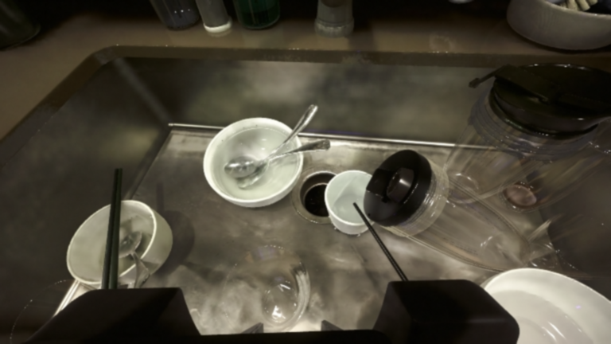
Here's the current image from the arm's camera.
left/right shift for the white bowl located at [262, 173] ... 5.3 centimeters left.
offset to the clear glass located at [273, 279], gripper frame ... 3.0 centimeters left; 10.2 centimeters down; 16.0 centimeters forward.
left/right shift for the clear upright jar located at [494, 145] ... 21.7 centimeters right.
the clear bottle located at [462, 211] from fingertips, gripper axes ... 18.1 centimeters right; 2.2 centimeters up; 10.7 centimeters forward.
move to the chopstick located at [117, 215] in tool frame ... 24.1 centimeters left; 1.3 centimeters down; 18.7 centimeters forward.
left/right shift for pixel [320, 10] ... 3.9 centimeters right.
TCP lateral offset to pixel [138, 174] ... 30.0 centimeters left.
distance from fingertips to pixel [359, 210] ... 19.9 centimeters.
